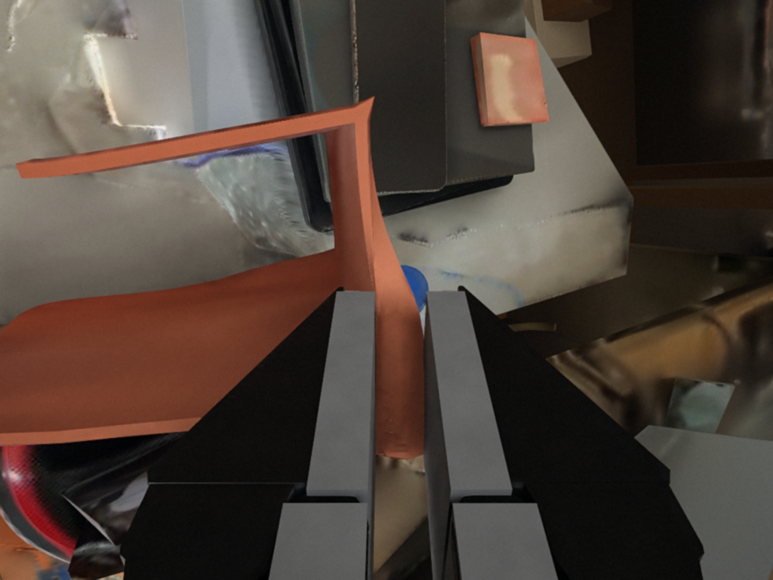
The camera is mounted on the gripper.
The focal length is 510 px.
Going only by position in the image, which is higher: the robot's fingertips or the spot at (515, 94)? The spot at (515, 94).
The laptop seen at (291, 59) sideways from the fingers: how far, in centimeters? Left 7.5cm.
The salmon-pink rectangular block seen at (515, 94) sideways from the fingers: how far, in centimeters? Right 10.0cm.
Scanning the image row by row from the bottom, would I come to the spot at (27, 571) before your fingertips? Yes.
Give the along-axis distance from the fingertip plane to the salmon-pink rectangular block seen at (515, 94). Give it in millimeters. 359mm.
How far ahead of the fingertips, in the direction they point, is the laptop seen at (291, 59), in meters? 0.358m.
